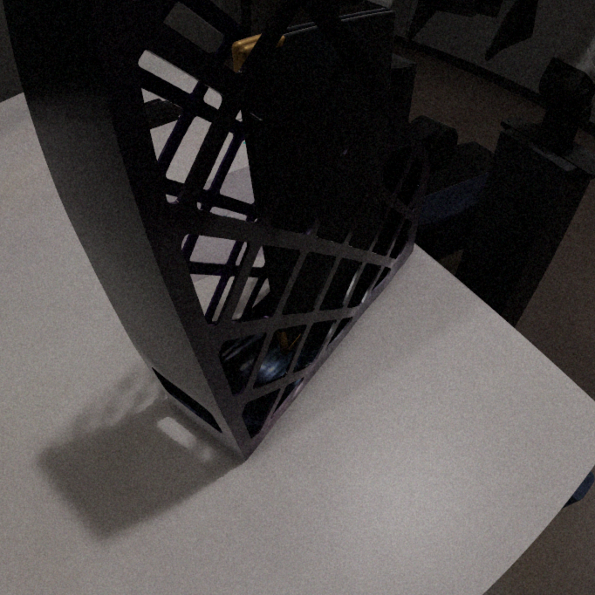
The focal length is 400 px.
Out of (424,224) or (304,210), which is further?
(424,224)

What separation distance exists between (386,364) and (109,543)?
0.24m

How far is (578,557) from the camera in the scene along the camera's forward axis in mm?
705

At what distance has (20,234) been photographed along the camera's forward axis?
16.75 inches

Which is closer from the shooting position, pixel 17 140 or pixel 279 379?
pixel 279 379

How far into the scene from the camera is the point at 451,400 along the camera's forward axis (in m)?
0.27

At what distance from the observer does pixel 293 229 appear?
9.29 inches

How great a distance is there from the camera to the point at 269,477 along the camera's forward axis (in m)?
0.24

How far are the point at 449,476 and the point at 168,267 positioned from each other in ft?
0.71

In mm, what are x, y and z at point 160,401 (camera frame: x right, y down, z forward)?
(-102, 75, 280)

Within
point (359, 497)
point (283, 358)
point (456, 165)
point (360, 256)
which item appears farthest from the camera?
point (456, 165)

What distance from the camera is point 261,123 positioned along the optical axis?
0.565 feet

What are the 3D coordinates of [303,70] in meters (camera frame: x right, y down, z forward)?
(-0.001, -0.111, 0.176)

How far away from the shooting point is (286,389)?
0.28m

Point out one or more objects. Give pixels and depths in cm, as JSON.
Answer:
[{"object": "dark magazine file holder", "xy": [100, 95], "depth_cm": 8.0}]

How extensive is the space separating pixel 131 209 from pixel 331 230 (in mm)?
190

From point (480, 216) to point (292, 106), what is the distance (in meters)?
0.63

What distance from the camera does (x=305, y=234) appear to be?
0.19 metres
